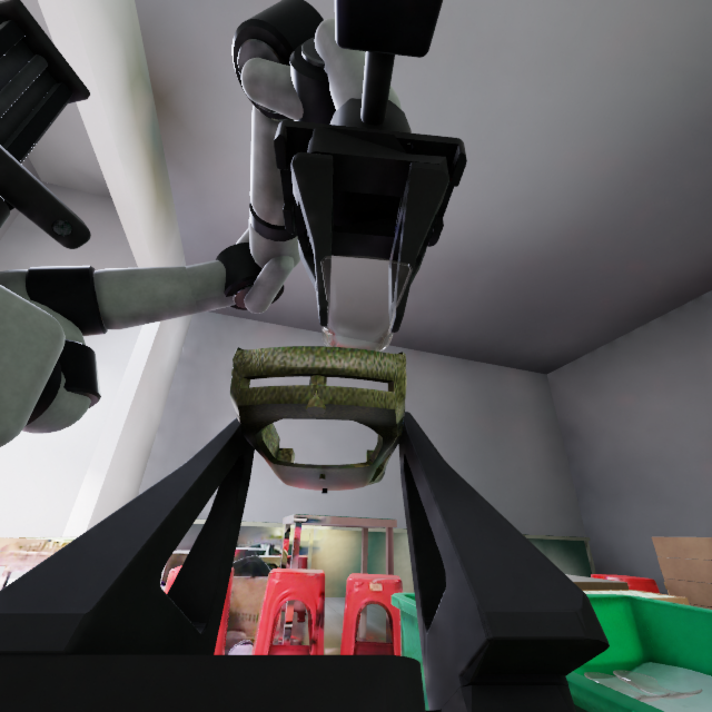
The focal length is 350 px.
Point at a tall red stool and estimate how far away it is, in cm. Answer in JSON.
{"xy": [283, 585], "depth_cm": 165.1}
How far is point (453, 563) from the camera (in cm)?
6.7
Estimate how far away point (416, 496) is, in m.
0.113
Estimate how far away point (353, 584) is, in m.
1.746
